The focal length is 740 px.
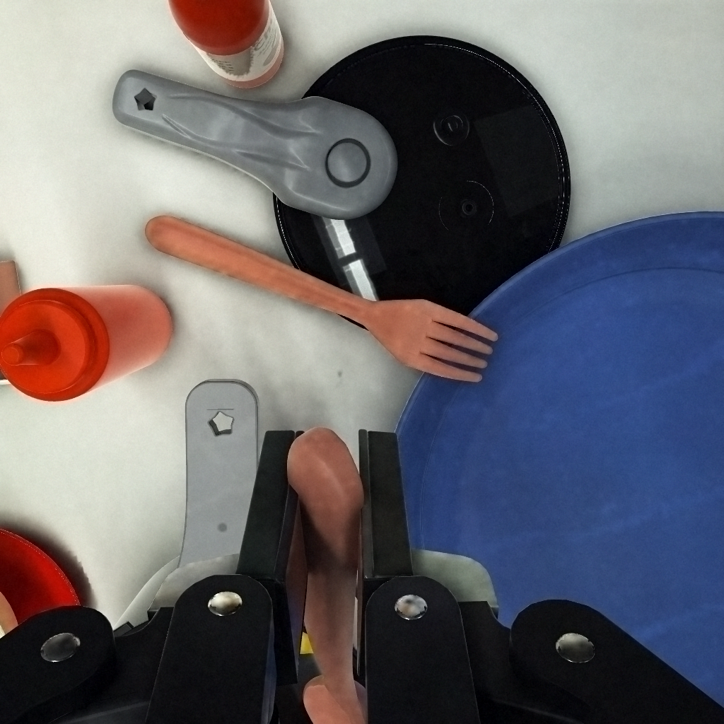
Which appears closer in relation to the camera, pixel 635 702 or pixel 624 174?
pixel 635 702

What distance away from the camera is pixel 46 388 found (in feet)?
0.717

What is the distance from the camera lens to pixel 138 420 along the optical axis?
31.5 centimetres

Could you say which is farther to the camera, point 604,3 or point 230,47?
point 604,3

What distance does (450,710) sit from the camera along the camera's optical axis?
77 millimetres

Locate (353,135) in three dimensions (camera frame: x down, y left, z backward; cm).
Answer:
(-8.7, 0.3, -28.5)

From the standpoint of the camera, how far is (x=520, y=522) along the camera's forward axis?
320mm

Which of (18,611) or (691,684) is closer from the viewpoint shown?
(691,684)

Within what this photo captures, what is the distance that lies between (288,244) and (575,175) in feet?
0.407

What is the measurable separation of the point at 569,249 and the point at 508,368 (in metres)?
0.060

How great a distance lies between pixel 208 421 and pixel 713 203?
0.750 ft

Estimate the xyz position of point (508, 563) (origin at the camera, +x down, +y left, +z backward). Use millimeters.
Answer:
(88, -64, -322)

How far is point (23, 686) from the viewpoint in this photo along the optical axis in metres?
0.082

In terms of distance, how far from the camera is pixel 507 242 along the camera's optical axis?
0.977 feet

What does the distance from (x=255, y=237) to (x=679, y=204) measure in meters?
0.180

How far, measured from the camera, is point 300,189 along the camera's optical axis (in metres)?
0.286

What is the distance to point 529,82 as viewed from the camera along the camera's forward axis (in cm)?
29.5
